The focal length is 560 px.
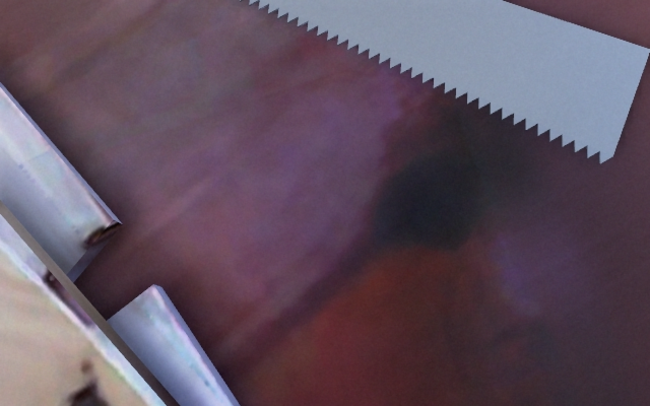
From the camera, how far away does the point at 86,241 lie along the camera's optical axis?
18.5cm

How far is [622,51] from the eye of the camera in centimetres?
18.9

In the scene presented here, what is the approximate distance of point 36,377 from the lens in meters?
0.167

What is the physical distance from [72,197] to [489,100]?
0.144 m

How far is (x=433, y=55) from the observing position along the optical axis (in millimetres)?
196

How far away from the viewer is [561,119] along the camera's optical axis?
0.185 m

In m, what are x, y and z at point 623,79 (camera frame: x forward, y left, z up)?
(0.186, -0.098, 0.041)

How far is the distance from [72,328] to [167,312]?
27mm

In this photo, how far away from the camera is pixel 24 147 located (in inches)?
7.75

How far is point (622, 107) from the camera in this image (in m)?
0.184

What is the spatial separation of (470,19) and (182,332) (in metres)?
0.143

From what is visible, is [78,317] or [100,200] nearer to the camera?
[78,317]

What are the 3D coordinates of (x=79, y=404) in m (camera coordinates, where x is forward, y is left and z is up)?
(0.163, 0.071, -0.058)

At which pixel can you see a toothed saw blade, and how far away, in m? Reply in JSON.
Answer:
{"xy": [477, 40], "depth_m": 0.196}

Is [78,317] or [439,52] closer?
[78,317]

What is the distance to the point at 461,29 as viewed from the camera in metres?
0.197
